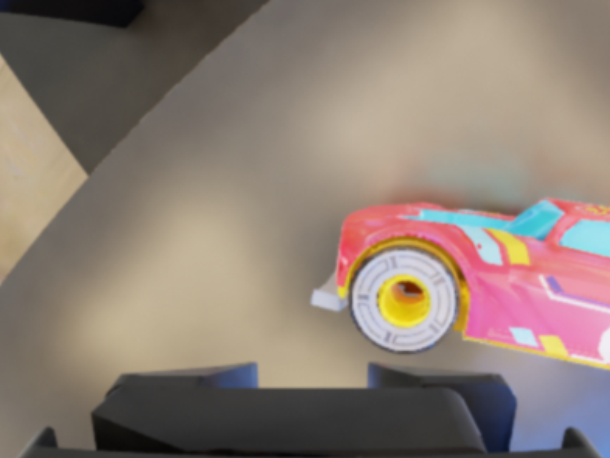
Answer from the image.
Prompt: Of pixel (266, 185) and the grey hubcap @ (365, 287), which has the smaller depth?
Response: grey hubcap @ (365, 287)

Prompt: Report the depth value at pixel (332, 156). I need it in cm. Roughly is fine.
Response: 32

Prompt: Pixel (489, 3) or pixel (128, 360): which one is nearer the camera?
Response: pixel (489, 3)

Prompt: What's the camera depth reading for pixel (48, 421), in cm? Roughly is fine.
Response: 42

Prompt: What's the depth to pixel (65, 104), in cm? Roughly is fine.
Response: 95

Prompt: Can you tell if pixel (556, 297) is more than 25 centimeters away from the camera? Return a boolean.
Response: false

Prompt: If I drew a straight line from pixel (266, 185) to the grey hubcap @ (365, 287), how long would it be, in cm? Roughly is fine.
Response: 13

